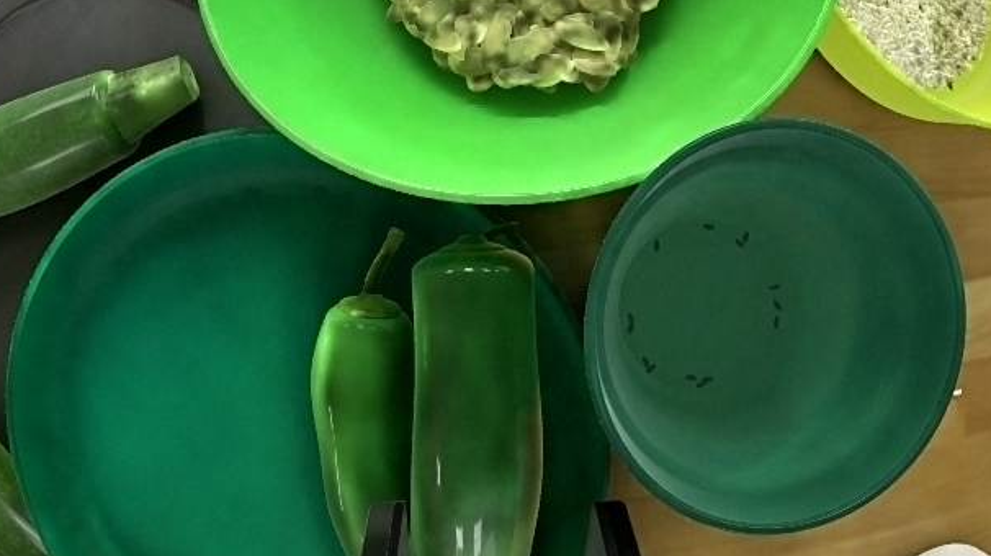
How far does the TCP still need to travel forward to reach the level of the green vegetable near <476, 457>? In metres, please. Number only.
0.006

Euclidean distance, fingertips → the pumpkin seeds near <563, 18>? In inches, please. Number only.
5.4

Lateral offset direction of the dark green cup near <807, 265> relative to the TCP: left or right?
right

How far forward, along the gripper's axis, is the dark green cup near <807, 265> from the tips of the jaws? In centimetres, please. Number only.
4.0

